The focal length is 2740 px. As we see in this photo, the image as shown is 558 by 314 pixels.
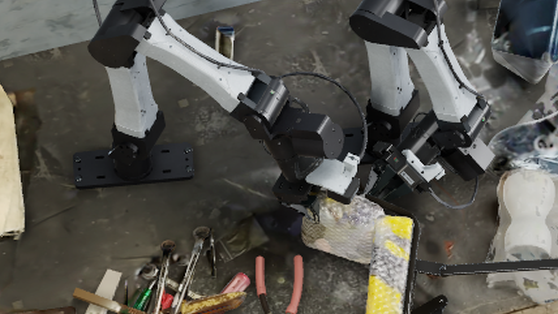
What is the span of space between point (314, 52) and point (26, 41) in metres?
0.494

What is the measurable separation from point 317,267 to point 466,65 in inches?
18.71

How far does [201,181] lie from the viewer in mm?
4565

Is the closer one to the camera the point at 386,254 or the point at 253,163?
the point at 386,254

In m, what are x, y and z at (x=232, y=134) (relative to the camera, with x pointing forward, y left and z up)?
(4.616, 0.078, 0.037)

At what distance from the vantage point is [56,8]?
15.224ft

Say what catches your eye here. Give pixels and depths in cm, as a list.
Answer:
- dark blue container (528, 35): 449.4 cm

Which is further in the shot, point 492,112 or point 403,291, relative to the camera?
point 492,112

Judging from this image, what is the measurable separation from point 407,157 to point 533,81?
37.3 cm

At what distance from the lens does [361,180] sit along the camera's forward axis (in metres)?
4.557

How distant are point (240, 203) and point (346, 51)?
0.357 meters

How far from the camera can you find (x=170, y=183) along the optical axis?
4.565 metres

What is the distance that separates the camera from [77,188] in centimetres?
456.0

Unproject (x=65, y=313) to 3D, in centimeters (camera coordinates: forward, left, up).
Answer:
(440.5, 34.3, -25.2)

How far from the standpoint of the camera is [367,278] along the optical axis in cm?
445.1

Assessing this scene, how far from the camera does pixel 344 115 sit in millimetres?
4632

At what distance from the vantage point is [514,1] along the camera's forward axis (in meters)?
4.566
